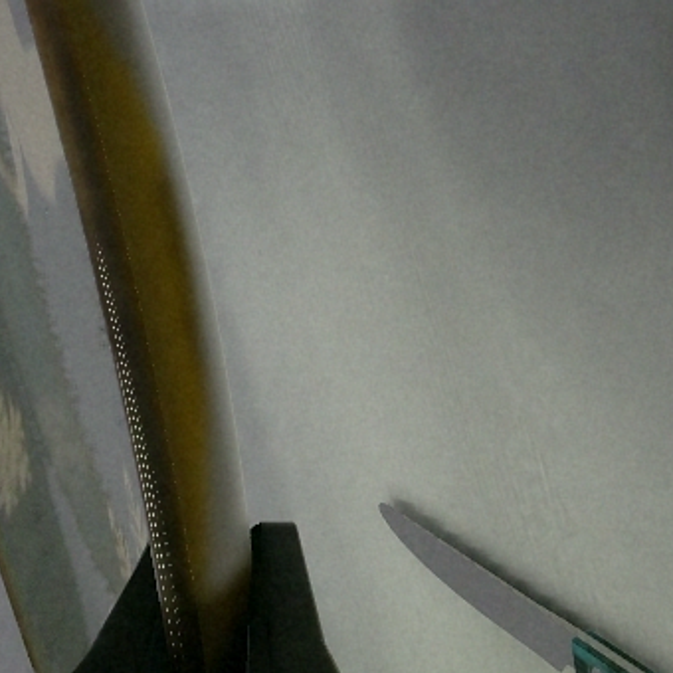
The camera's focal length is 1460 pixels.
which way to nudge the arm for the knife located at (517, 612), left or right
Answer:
The knife? right.
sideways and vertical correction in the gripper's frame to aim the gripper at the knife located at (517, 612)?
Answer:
It's 7.0cm right and 14.4cm down.
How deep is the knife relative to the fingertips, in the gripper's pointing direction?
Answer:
About 21.2cm.
